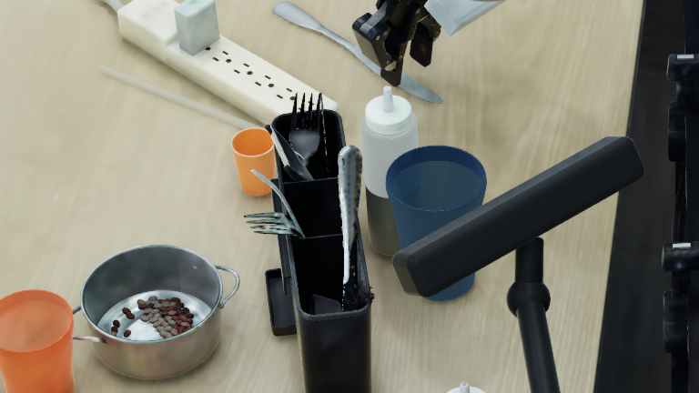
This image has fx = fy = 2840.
Find the distance between the silver utensil near column 306, row 22 and the camera.
[1] 4.7 meters [2] 1.0 meters [3] 2.8 meters [4] 1.6 meters
3
Work out how far the point at column 253, row 379 is from the black utensil near column 303, row 175.
[1] 0.3 meters [2] 0.2 meters
2
How far is the thin translucent strip near column 169, row 96 from me, looking through this camera?
[1] 2.7 meters [2] 3.9 meters
1
Depth to the silver metal pot near column 170, row 358, please.
[1] 1.4 meters [2] 2.4 meters
2
